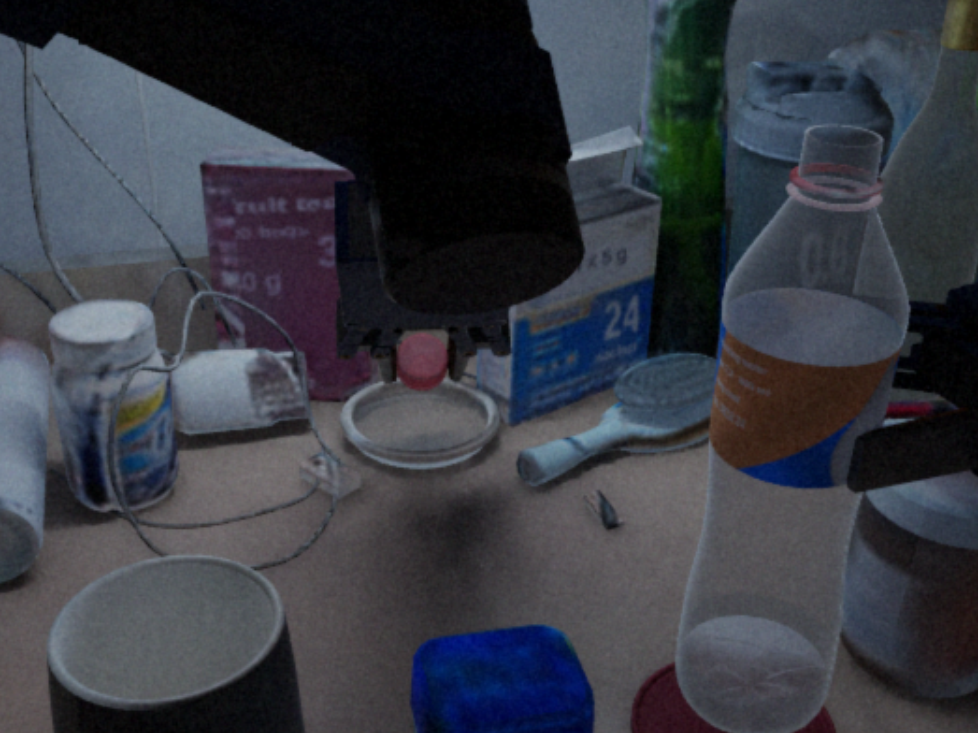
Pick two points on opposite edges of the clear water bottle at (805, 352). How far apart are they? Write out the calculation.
True size ≈ 24.7 cm
Edges: (725, 730), (854, 127)
Apparent size = √((854 - 725)² + (730 - 127)²) = 617 px
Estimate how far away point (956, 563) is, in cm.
52.1
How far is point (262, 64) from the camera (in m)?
0.297
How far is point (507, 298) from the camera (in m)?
0.382
